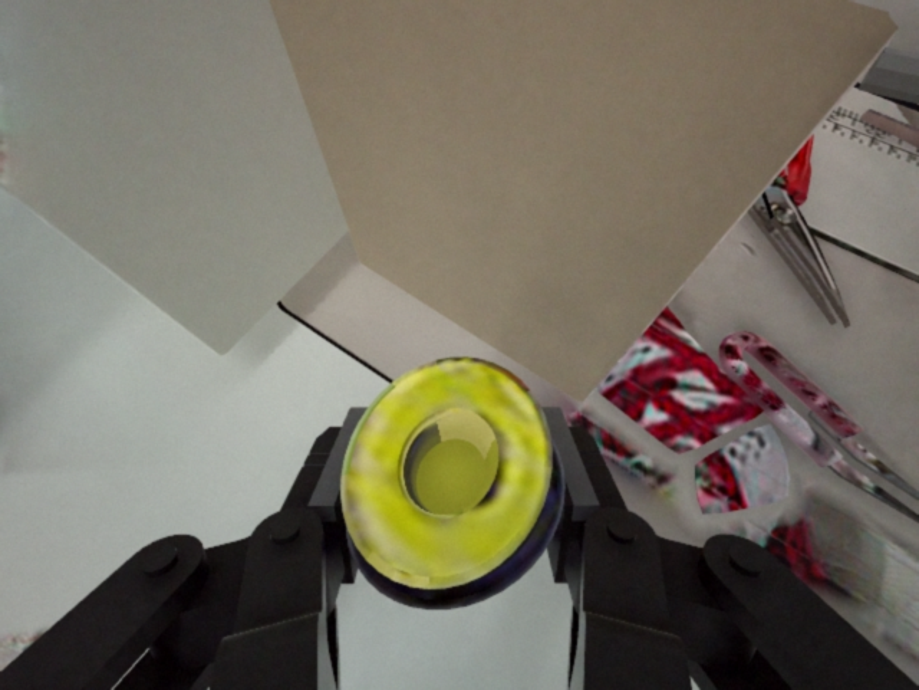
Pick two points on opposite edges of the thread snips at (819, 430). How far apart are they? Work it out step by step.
Physical span ≈ 2.4 cm
Edges: (802, 449), (842, 408)
Apparent span = √((842 - 802)² + (449 - 408)²) = 57 px
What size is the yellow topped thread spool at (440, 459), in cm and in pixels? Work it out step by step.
Physical span ≈ 3.9 cm
Edges: (410, 369), (487, 599)
Apparent span = √((487 - 410)² + (599 - 369)²) = 243 px
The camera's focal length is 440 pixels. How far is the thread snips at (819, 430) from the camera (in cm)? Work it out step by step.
Depth = focal length × physical span / apparent span = 440 × 2.4 / 57 = 18.5 cm
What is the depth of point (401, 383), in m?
0.073
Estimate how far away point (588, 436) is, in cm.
10.9
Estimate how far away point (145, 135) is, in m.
0.100
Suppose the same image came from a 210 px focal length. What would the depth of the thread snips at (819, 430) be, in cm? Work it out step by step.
Depth = focal length × physical span / apparent span = 210 × 2.4 / 57 = 8.8 cm
